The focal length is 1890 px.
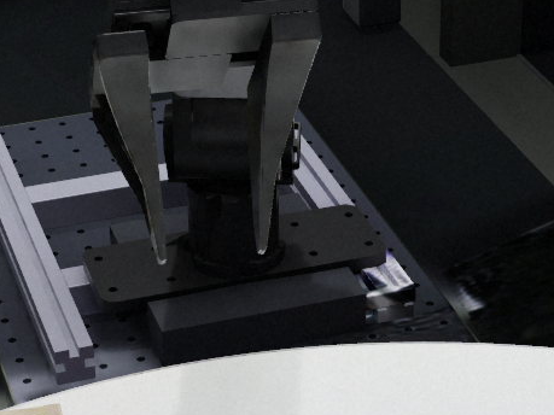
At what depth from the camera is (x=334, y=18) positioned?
5.739ft

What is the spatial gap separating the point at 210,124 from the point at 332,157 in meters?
0.31

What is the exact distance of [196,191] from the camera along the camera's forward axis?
4.082 ft

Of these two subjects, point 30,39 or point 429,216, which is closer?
point 429,216

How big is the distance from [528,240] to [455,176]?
0.359 feet

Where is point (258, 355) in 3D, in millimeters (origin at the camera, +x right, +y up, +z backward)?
(-10, -84, -1073)

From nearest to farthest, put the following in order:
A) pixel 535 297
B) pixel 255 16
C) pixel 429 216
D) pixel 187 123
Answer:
pixel 255 16 → pixel 187 123 → pixel 535 297 → pixel 429 216

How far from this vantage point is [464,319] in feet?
4.27

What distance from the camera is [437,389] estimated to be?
104.5 centimetres

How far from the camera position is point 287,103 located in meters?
0.80

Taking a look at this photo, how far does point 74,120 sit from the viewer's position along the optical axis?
1550mm

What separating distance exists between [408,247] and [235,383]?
14.25 inches

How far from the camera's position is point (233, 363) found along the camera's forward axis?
1.07 m

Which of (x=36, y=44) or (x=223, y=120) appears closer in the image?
(x=223, y=120)

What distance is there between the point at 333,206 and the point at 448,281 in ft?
0.32

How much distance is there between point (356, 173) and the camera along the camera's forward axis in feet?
4.88

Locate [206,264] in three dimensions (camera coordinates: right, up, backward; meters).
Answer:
(-0.047, -0.038, -1.258)

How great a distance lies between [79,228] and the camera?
139.4 centimetres

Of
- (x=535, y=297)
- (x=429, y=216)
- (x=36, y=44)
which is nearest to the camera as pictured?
(x=535, y=297)

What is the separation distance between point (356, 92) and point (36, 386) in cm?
50.3

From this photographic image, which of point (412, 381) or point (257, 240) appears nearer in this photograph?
point (257, 240)

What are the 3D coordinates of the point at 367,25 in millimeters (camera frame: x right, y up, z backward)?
(81, 164, -1709)

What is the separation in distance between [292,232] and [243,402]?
29.1 centimetres
